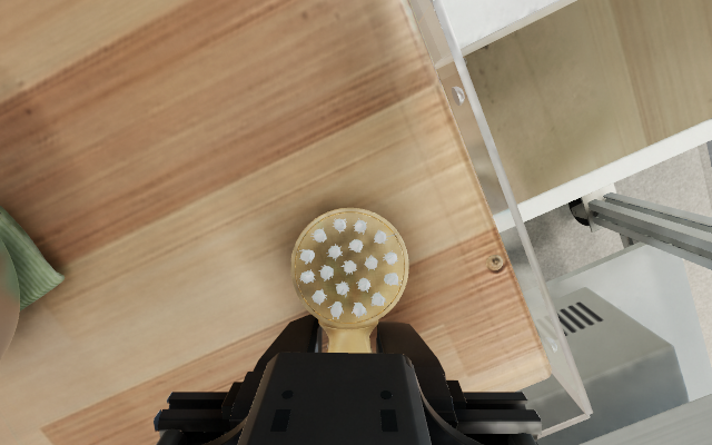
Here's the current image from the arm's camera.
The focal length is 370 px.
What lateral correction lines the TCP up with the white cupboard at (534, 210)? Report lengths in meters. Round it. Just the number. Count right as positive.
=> 0.11
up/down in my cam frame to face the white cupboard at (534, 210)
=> up
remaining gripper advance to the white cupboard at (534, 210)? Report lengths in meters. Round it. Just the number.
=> 0.09
